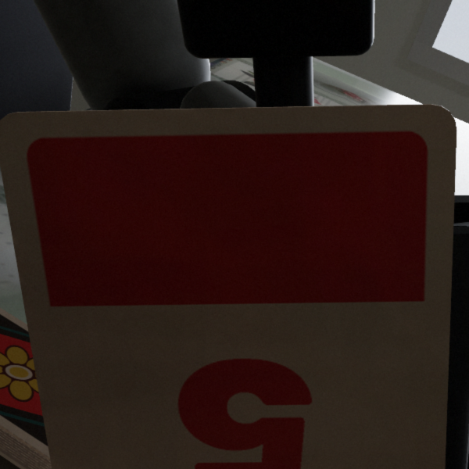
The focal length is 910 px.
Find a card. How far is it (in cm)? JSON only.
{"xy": [316, 297], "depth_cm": 11.4}
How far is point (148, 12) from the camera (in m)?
0.351
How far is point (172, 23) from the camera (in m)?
0.355
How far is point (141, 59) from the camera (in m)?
0.347
